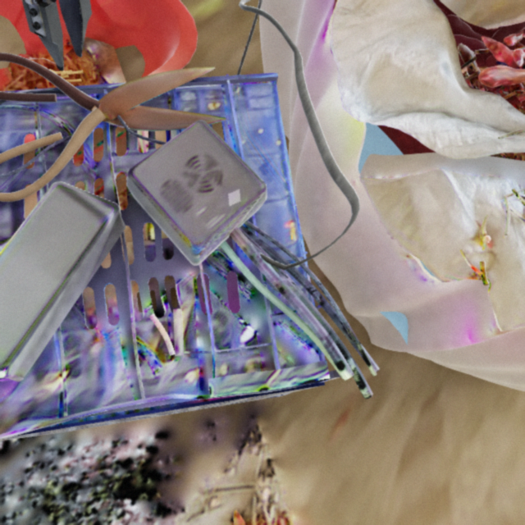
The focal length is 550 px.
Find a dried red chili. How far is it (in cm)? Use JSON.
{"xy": [509, 73], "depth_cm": 58.7}
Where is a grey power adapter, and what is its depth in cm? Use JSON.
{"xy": [217, 184], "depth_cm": 40.5}
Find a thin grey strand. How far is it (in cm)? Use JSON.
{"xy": [329, 163], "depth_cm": 44.2}
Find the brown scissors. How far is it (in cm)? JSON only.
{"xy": [128, 110], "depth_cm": 45.5}
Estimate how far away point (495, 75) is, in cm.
58.2
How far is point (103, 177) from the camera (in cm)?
45.4
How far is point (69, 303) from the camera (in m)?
0.405
